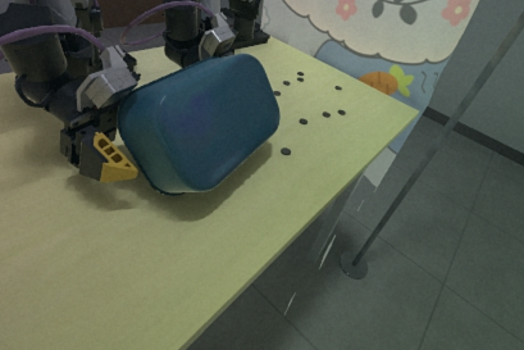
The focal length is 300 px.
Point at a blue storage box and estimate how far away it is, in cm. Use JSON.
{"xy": [162, 135], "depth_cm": 33.7}
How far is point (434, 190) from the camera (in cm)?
176.4
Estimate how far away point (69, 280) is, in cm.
31.7
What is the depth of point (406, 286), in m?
1.233
